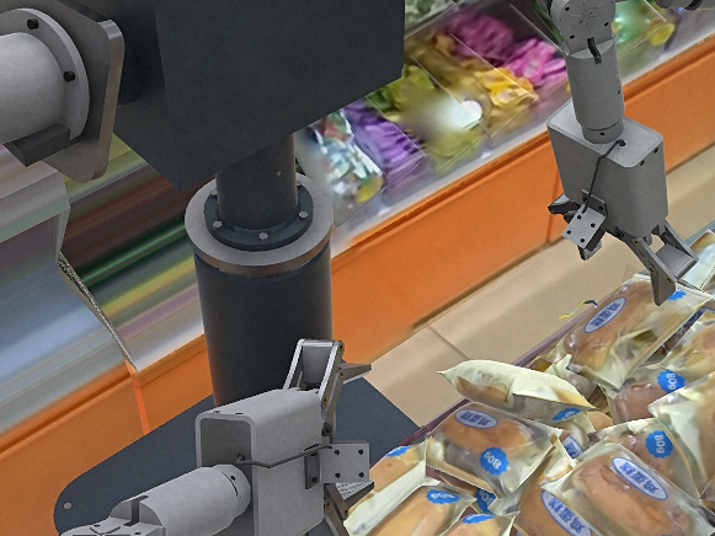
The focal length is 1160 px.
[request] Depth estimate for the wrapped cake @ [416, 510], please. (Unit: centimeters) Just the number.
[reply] 106.8
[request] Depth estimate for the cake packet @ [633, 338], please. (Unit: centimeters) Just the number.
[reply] 113.3
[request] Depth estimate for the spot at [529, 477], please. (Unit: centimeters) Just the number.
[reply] 107.1
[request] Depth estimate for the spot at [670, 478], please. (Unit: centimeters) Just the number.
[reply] 104.6
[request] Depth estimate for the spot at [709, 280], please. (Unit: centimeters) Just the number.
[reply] 131.0
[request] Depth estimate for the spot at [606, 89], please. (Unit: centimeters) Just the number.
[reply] 91.2
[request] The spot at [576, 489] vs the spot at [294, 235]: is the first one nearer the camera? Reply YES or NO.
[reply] YES
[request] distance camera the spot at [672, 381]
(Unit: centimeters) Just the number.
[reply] 110.6
